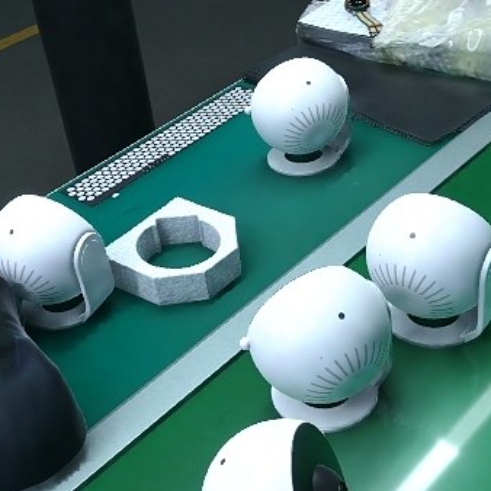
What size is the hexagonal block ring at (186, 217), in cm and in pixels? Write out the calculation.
True span: about 13.4 cm
Edge pixels: (129, 293), (235, 218)
Span in the image = sqrt((235 - 129)^2 + (293 - 218)^2) = 130 px
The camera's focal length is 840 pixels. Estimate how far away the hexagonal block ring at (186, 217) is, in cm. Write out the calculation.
Distance from the camera = focal length * true span / span in the image = 840 * 13.4 / 130 = 86.6 cm
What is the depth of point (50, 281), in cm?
77.1
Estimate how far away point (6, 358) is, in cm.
66.7
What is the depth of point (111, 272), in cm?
82.0
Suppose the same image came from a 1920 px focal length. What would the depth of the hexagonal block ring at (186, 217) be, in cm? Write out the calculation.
Distance from the camera = focal length * true span / span in the image = 1920 * 13.4 / 130 = 197.9 cm
